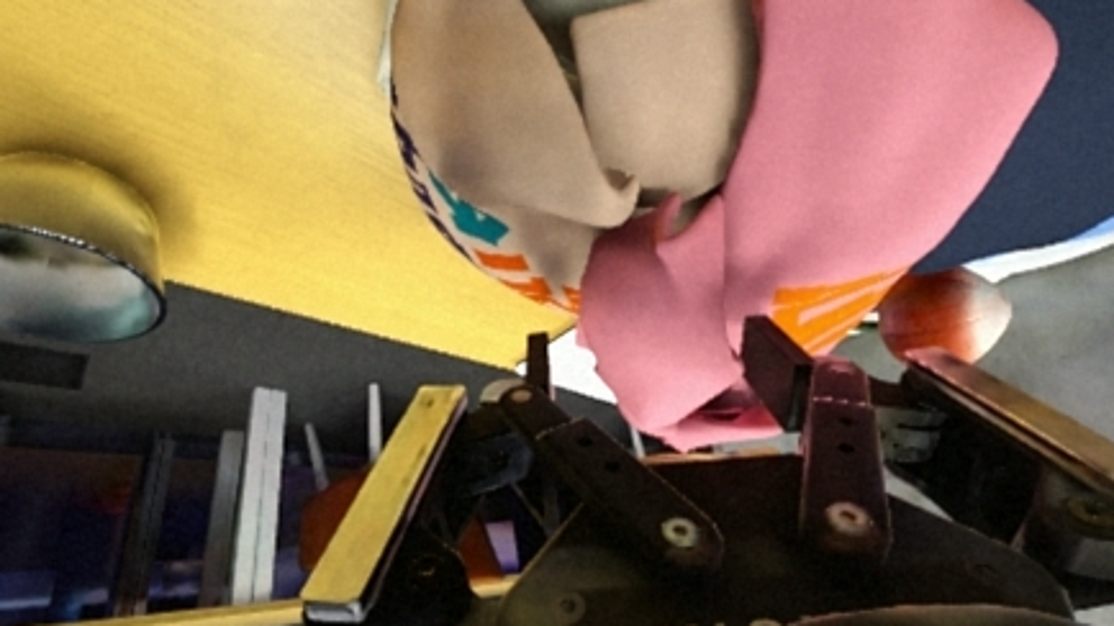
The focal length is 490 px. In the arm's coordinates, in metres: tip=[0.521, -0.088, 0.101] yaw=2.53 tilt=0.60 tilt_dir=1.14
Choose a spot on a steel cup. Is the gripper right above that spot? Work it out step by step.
Steel cup: pixel (96, 273)
Spot straight below the gripper: (636, 317)
Error right in the image ~ -0.246 m
Error up in the image ~ -0.041 m (as if seen from straight overhead; perspective puts the point's pixel above the landing spot)
Image right, in the arm's axes = (cos(yaw), sin(yaw)) = (cos(2.53), sin(2.53)) = (-0.819, 0.574)
Image up, in the arm's axes = (-sin(yaw), cos(yaw)) = (-0.574, -0.819)
Move = error right * image right + error up * image up = -0.246 * (-0.819, 0.574) + (-0.041) * (-0.574, -0.819) = (0.225, -0.108) m
Target = tip + move = (0.521, -0.088) + (0.225, -0.108) = (0.746, -0.196) m
Length of the move = sqrt(0.225**2 + (-0.108)**2) = 0.250 m
Lined up (within 0.02 m)? 0.250 >= 0.02, so no
